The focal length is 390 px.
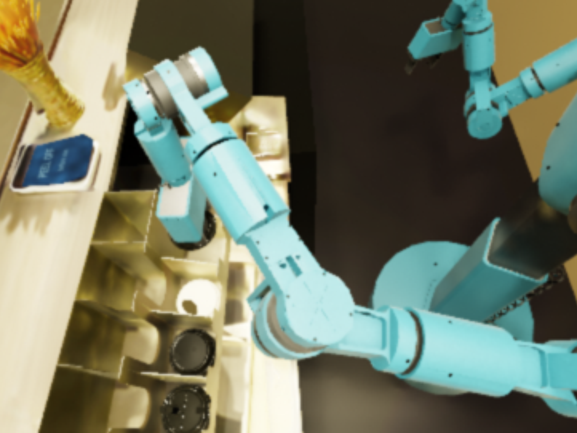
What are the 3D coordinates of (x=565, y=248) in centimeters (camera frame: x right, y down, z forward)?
(56.1, 6.6, 85.2)

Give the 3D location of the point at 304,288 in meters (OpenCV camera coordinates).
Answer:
(0.015, 0.070, 0.385)

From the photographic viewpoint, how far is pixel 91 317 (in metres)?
0.66

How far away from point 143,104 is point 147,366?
44.9cm

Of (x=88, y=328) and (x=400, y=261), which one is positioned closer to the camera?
(x=88, y=328)

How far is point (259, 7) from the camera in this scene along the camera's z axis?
1.60 m

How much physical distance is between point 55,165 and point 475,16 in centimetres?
102.1

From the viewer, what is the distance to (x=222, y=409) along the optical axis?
0.89 m

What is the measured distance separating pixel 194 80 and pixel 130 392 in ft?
1.97

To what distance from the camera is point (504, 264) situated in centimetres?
99.4

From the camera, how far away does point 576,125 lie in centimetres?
65.3

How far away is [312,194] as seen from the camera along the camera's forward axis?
146.6 centimetres

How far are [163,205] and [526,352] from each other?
19.78 inches

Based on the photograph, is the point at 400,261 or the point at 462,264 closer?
the point at 462,264

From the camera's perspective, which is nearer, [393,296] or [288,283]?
[288,283]

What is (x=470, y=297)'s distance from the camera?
120.2 cm

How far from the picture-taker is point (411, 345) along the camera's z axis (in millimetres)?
438
